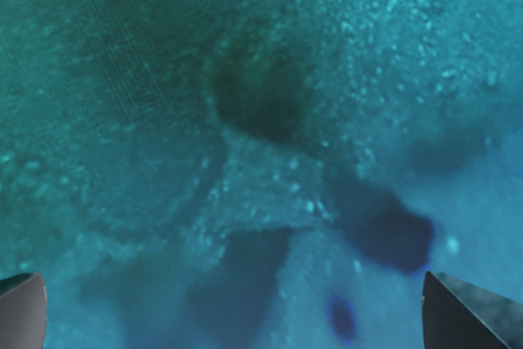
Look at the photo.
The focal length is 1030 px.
[INFO] left/right shift for point (507, 205) (centimeters; count left as positive): -8.2
[INFO] left/right shift for point (391, 26) (centimeters; positive means left): -4.4
[INFO] left/right shift for point (47, 348) (centimeters; positive means left): +6.1
[INFO] distance camera to point (507, 205) (centimeters): 34.6
